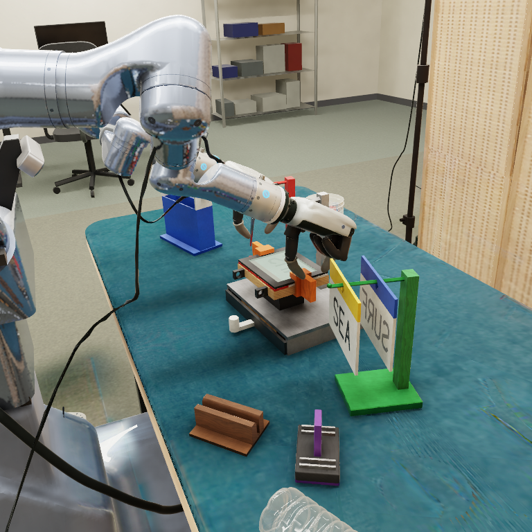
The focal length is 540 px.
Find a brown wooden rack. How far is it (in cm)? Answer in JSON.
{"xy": [216, 430], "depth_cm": 75.0}
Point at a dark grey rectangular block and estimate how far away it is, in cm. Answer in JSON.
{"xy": [322, 465], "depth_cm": 66.0}
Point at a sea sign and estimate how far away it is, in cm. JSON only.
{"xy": [341, 315], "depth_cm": 74.5}
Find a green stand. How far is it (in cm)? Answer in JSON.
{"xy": [377, 393], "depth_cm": 79.2}
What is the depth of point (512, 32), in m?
1.594
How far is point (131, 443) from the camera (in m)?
1.321
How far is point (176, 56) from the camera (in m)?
0.489
